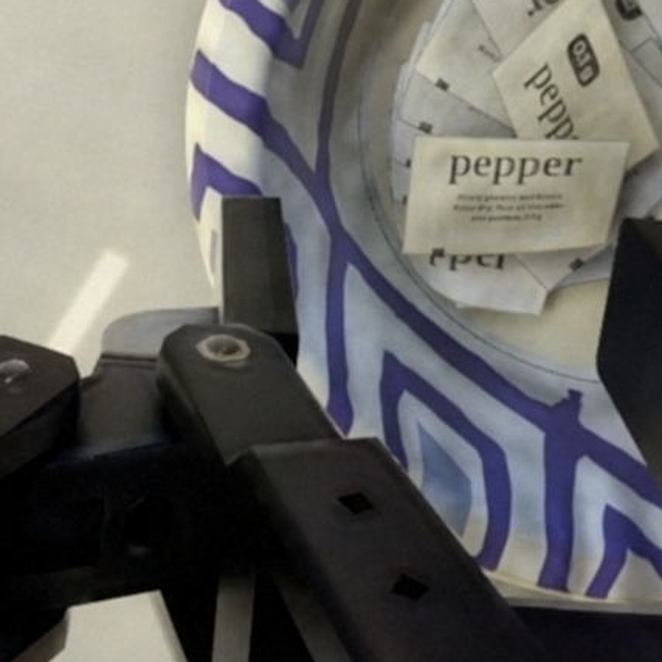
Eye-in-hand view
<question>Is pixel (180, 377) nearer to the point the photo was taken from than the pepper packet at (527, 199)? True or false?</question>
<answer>true</answer>
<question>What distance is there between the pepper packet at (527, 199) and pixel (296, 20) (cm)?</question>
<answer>approximately 5.3 centimetres</answer>
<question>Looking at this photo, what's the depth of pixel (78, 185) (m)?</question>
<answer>approximately 0.245 metres</answer>
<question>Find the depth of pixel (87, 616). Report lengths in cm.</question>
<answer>approximately 27.5 centimetres</answer>
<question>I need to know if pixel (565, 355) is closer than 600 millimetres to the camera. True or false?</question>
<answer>true</answer>
